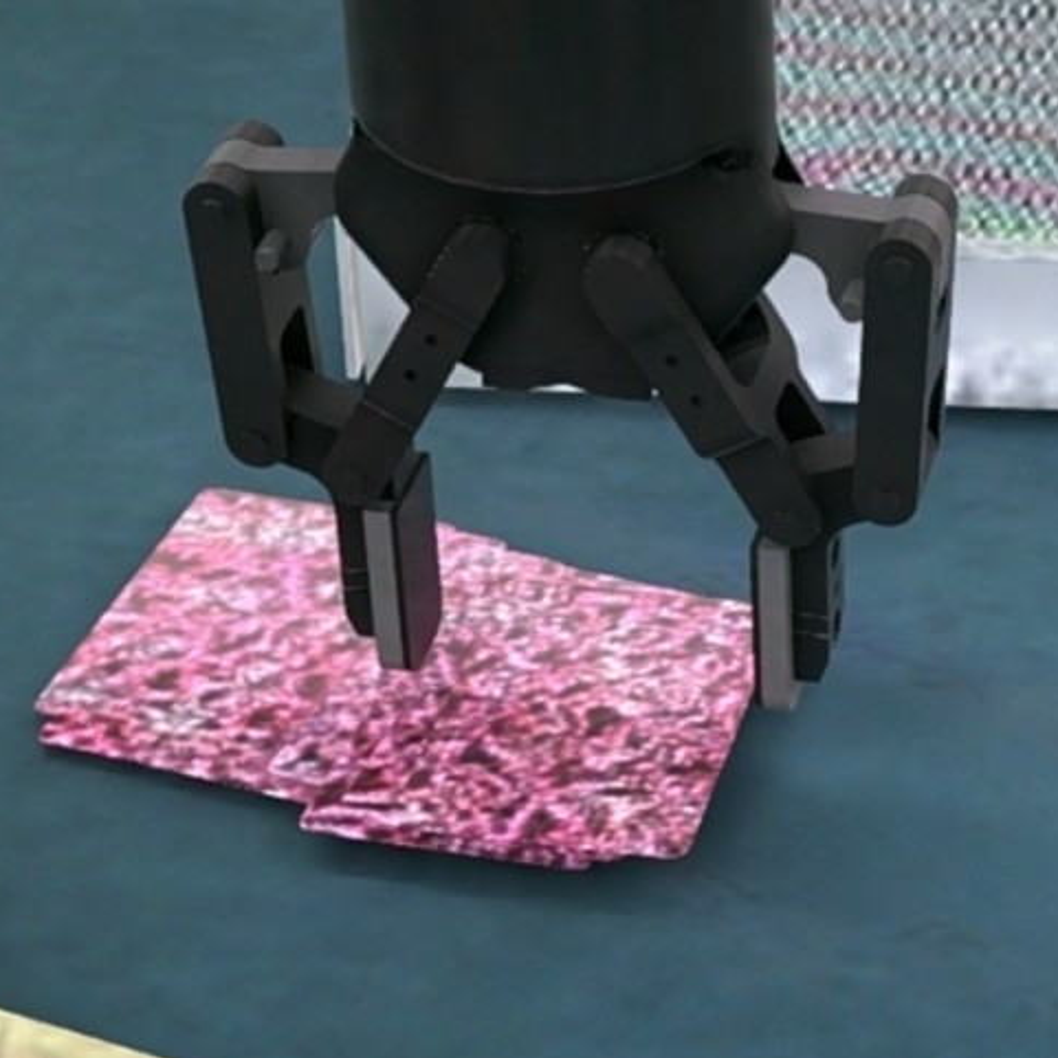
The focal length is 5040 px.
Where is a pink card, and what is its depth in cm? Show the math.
Position in the image: (570, 713)
Edges: (447, 700), (734, 733)
Size in pixels = √((734 − 447)² + (733 − 700)²) = 289 px
True size ≈ 5.6 cm
Depth = focal length × true size ÷ size in pixels = 5040 × 5.6 ÷ 289 = 97.7 cm
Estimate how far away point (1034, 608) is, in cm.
100.8
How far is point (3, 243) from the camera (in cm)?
114.2
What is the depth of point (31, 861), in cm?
94.3
